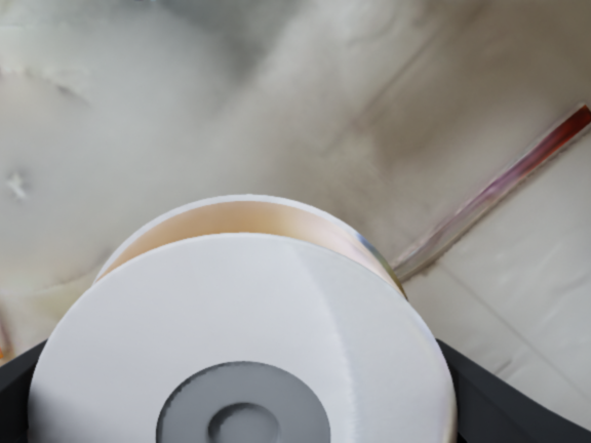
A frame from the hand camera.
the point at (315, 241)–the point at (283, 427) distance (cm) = 3.1
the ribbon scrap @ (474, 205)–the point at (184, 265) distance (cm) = 13.7
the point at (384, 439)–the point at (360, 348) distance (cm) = 1.7
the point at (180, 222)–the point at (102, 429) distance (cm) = 3.6
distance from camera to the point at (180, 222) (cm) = 10.1
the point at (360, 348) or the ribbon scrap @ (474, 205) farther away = ribbon scrap @ (474, 205)
